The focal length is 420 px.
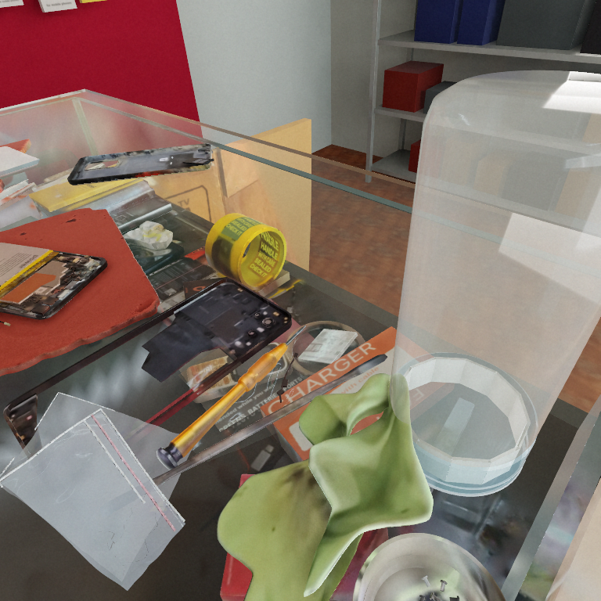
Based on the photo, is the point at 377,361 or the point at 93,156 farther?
the point at 93,156

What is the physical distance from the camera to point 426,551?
6.18 inches

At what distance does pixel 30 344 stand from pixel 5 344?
0.056 feet

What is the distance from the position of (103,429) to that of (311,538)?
0.114 m

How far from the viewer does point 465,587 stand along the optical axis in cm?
15.2

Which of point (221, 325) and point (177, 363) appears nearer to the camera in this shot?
point (177, 363)

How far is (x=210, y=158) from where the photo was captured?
1.649 feet

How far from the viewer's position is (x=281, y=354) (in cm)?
25.5

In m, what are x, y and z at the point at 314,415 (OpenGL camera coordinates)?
(0.007, -0.059, -0.220)

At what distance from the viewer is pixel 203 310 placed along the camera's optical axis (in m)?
0.296

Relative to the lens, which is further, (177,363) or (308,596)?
(177,363)

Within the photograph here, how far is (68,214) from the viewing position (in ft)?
1.368

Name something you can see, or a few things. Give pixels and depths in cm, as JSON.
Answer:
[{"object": "phone electronics", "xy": [55, 277], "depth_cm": 32.2}, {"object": "gray phone back cover", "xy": [127, 165], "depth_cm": 51.7}, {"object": "green cloth", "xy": [320, 511], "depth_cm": 17.6}, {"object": "clear plastic jar", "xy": [494, 243], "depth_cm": 11.3}, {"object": "translucent plastic zip bag", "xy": [90, 481], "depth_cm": 19.0}, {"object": "black phone back housing", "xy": [207, 314], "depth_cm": 29.3}]

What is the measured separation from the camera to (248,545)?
0.174 m

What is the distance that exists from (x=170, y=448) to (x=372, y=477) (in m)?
0.097

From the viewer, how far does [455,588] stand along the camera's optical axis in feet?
0.502

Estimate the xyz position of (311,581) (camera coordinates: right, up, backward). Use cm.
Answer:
(0.4, -9.5, -14.3)

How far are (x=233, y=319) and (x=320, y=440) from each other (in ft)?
0.366
